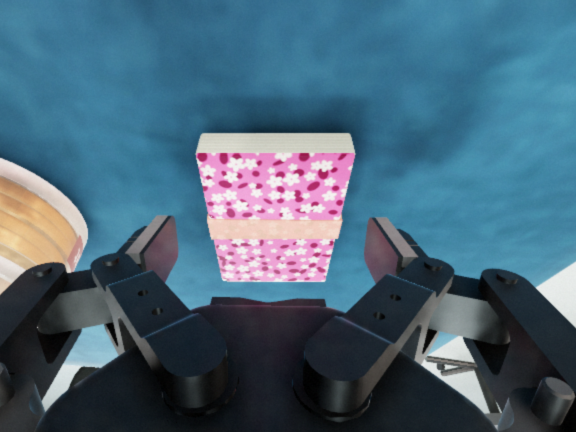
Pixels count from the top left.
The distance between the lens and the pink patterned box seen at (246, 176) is 13 centimetres.
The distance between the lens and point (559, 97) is 13 centimetres.
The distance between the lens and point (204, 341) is 6 centimetres.
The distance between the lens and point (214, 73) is 11 centimetres.
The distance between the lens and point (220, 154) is 12 centimetres.
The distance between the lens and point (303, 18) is 10 centimetres.
